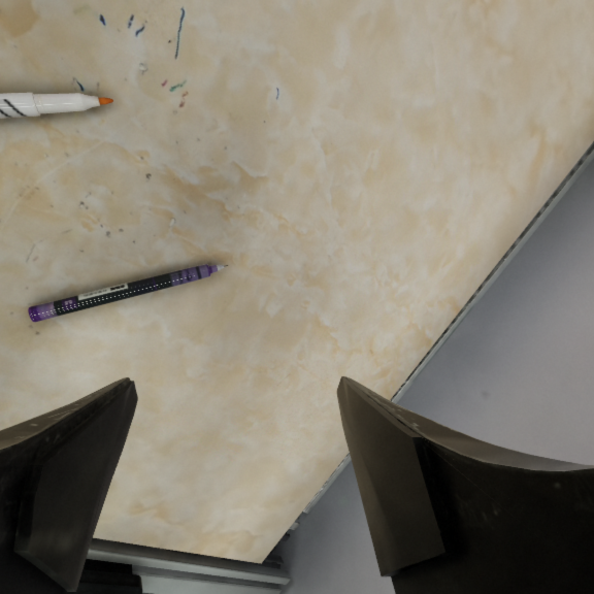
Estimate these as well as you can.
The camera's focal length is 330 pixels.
Input: Distance of the black pen at pixel <110, 297> from the gripper fingertips, in m?
Output: From the end effector fingertips to the black pen at pixel <110, 297> it is 0.110 m.
Input: Distance of the spot at <132, 176> from the gripper fingertips, in m?
Output: From the end effector fingertips to the spot at <132, 176> it is 0.137 m.
